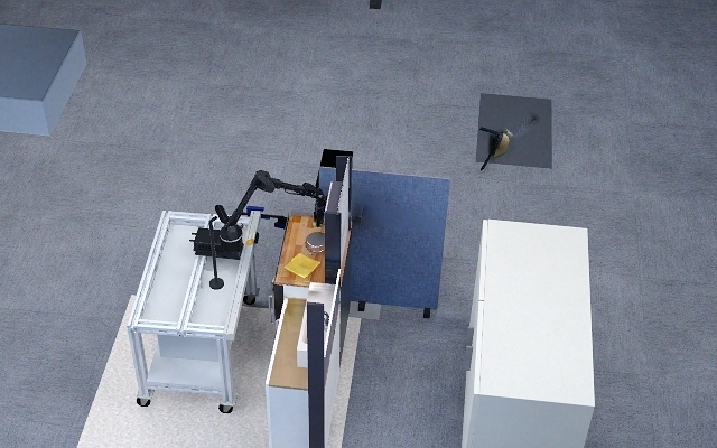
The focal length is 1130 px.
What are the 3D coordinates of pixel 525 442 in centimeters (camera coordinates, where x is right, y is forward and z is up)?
(60.9, 412.0, -79.6)

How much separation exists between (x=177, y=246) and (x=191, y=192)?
3.344 ft

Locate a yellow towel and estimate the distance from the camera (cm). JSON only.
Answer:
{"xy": [299, 262], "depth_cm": 466.6}

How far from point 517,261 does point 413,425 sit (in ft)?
2.794

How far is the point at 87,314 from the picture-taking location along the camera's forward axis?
5152mm

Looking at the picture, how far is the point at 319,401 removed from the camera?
14.198 feet

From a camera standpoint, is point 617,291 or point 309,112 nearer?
point 617,291

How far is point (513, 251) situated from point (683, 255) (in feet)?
4.609

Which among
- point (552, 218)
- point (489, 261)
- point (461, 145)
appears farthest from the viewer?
point (461, 145)

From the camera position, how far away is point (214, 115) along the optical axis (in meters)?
6.214

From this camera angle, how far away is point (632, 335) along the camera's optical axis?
5.119 meters

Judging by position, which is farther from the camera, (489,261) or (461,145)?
(461,145)

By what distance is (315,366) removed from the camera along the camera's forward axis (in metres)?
4.187

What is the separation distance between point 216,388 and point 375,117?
2.147 meters

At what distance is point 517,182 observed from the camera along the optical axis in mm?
5864

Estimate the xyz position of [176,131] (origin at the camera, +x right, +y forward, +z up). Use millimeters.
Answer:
(-981, 6110, 498)

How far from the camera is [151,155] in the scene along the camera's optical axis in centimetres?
596.5

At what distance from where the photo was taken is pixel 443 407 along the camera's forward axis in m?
4.809
